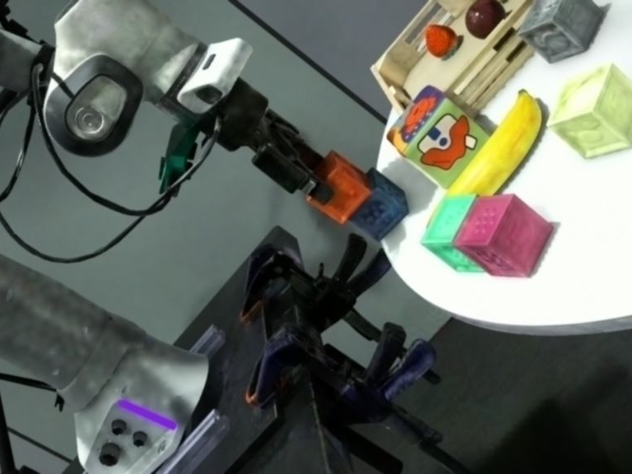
<question>In this picture, how far from the camera is the blue block at (390, 211) (m)? Leave out the unit.</question>
<answer>1.00</answer>
<question>In this picture, how far from the camera is the dark grey block at (571, 37) (m)? Leave out the unit.</question>
<answer>0.87</answer>
<question>In this picture, how far from the camera is the dark pink block at (493, 240) (m)? Leave out the unit.</question>
<answer>0.72</answer>
<question>In this picture, how far from the camera is the yellow banana at (479, 176) (m)? Leave out the unit.</question>
<answer>0.85</answer>
<question>In this picture, how far from the camera is the spot at (328, 247) (m)? Leave out the unit.</question>
<answer>2.06</answer>
<question>In this picture, how far from the camera is the lime green block at (580, 109) (m)? Leave out the unit.</question>
<answer>0.73</answer>
